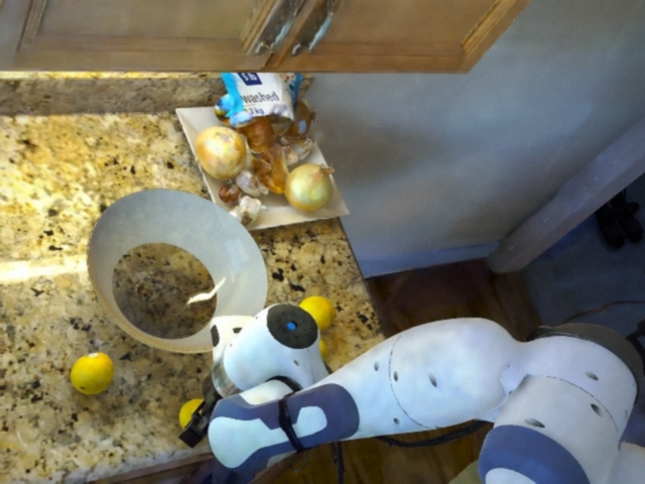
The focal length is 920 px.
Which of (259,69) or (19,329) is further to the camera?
(19,329)

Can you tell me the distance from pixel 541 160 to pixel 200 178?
1328 mm

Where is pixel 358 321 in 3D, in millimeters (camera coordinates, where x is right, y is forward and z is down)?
(65, 1680, 144)

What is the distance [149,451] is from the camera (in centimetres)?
137.8

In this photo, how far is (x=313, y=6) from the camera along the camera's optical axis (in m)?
1.080

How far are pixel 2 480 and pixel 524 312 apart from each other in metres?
2.255

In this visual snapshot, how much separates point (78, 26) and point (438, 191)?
1735mm

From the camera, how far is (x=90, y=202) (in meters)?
1.552

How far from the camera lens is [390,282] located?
117.98 inches

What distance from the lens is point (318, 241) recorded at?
5.688ft

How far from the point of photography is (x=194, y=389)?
146.2cm

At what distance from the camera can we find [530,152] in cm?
259.9

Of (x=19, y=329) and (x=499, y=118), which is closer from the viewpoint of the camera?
(x=19, y=329)

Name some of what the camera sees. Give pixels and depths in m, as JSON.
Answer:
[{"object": "white garlic", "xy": [247, 216], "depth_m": 1.619}, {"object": "bowl", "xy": [156, 272], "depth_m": 1.531}, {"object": "onion", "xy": [216, 149], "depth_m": 1.615}, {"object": "lemon", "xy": [101, 369], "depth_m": 1.349}]

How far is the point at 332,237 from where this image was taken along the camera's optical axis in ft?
5.753

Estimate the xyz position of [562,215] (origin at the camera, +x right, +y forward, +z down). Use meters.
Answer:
(0.771, 2.953, -0.086)

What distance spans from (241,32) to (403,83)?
95.2cm

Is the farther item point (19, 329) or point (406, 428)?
point (19, 329)
